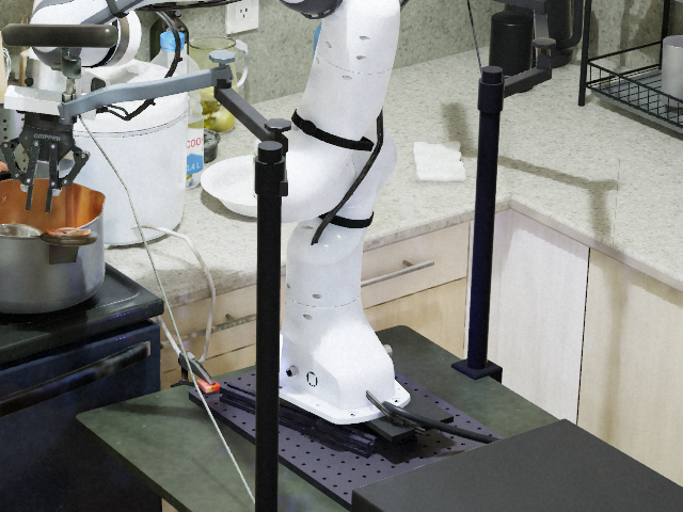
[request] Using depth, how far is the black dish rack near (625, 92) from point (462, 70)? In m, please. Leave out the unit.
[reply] 0.35
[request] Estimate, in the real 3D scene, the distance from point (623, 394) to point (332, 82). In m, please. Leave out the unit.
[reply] 1.04
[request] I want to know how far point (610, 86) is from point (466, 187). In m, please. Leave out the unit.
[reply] 0.50
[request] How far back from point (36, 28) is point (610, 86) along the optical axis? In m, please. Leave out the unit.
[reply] 1.21
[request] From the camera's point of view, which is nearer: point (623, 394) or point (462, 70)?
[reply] point (623, 394)
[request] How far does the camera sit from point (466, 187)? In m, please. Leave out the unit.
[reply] 4.15
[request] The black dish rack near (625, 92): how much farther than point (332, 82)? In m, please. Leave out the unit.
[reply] 1.26
